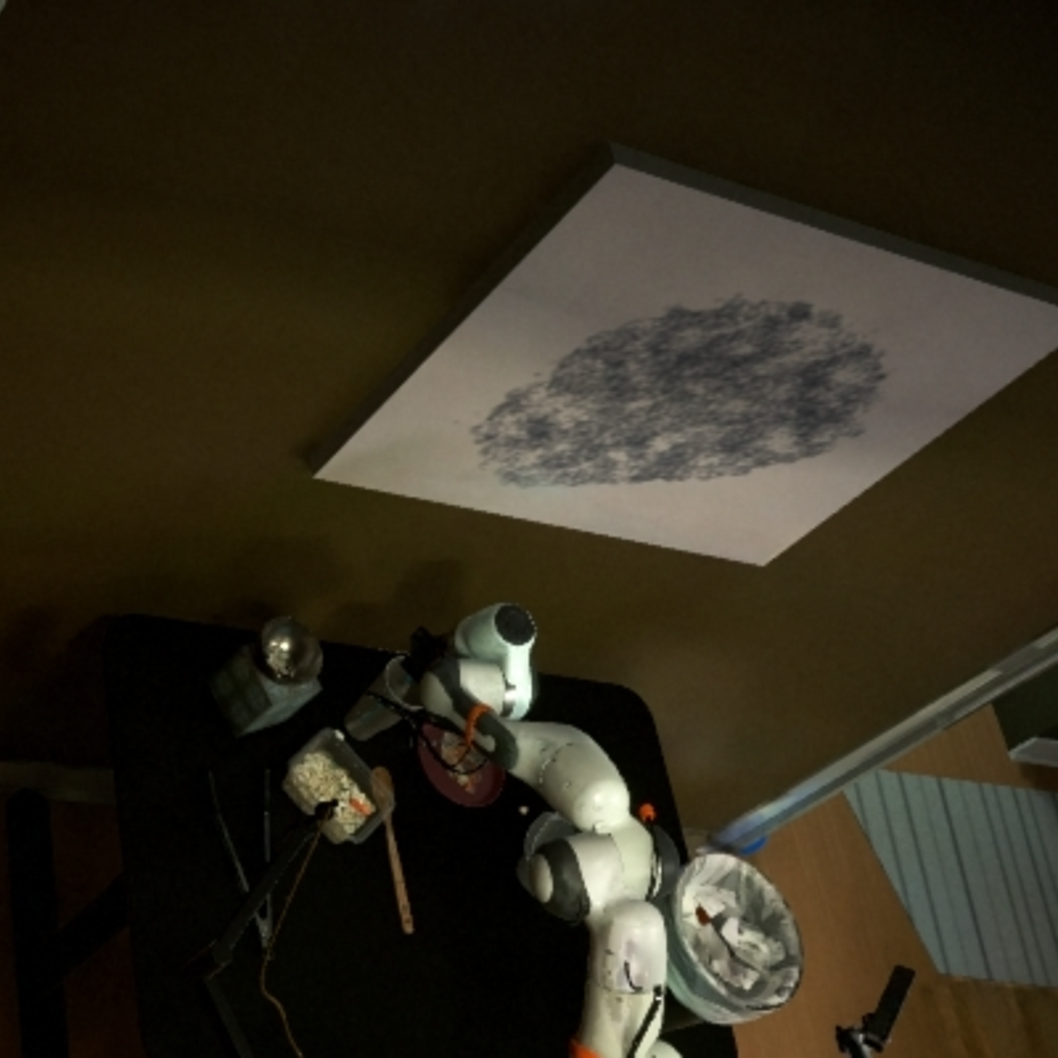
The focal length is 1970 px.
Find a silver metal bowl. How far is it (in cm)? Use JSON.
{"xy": [284, 630], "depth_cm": 332.5}
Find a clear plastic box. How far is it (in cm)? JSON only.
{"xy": [342, 760], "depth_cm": 338.8}
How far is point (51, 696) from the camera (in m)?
3.602
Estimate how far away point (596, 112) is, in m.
2.467
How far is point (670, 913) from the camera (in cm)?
330.2
